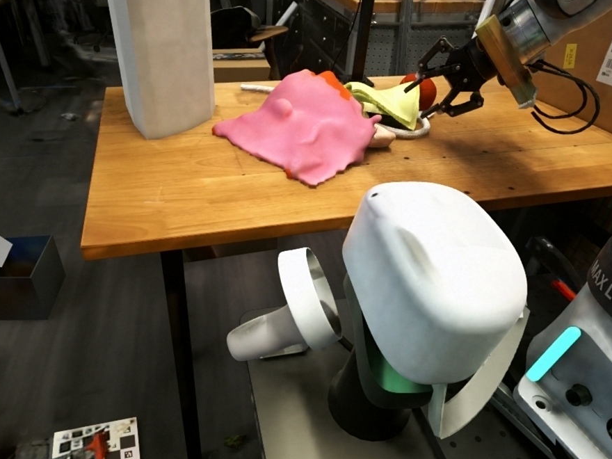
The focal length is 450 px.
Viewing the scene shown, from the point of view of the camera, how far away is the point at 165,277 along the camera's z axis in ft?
2.126

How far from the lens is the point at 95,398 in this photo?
132.2 cm

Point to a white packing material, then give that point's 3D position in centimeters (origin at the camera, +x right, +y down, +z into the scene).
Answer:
(158, 101), at (-25.1, -21.7, 75.3)

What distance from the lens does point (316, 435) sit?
1.366 feet

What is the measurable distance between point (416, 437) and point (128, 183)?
51.3 cm

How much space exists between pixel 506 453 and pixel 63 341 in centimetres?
149.4

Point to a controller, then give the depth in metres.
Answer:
(265,332), 0.410 metres

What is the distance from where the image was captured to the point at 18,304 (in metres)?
1.499

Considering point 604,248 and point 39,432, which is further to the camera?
point 39,432

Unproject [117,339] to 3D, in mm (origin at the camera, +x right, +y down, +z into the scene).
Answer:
(-653, 380, 1513)

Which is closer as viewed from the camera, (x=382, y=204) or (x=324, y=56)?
(x=382, y=204)

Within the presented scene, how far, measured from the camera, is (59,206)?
214.0cm

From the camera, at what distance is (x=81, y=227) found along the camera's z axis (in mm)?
2016

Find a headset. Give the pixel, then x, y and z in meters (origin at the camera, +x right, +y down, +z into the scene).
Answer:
(432, 271), at (0.081, 0.027, 0.288)

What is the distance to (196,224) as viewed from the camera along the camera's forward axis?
58.6cm

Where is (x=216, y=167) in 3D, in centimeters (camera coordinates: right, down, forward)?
(-14.5, -10.0, 71.8)

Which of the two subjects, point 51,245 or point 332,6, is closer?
point 51,245

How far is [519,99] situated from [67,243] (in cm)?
185.4

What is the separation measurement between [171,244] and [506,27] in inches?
23.69

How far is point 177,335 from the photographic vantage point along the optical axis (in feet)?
2.385
